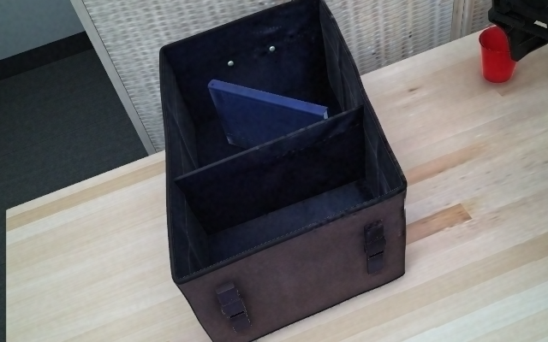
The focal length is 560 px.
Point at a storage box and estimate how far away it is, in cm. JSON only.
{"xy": [290, 191], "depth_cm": 86.7}
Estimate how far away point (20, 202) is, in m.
2.176
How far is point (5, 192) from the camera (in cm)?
222.8
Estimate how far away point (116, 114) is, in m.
2.430
